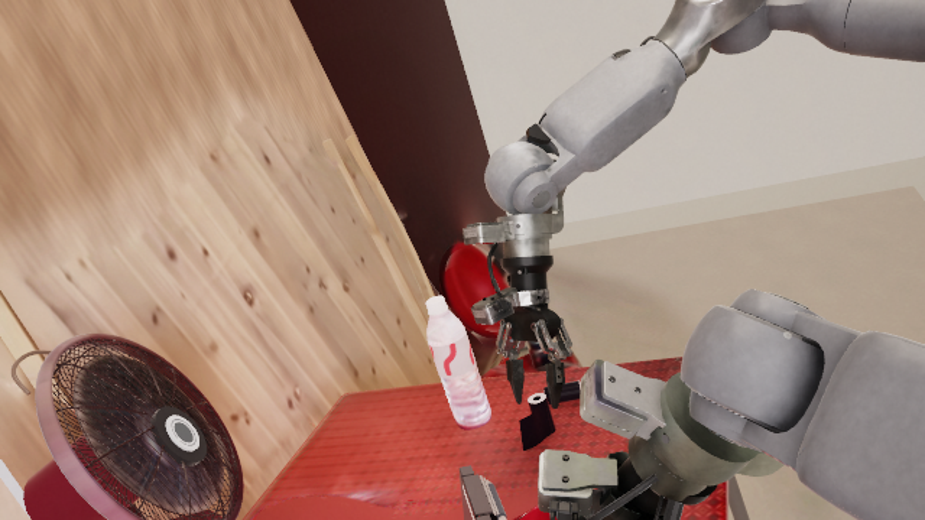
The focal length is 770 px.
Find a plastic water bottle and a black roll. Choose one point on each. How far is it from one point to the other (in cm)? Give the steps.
Plastic water bottle: at (460, 397), depth ≈ 121.0 cm
Black roll: at (542, 428), depth ≈ 114.5 cm
Difference across the image ≈ 12.8 cm
Depth difference = 121.0 - 114.5 = 6.5 cm
Distance = √(difference across the image² + depth difference²) = √(12.8² + 6.5²) = 14.4 cm
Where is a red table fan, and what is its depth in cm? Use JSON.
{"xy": [104, 399], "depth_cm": 87.2}
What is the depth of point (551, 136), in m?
1.015
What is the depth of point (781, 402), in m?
0.457
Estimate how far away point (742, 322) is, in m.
0.474
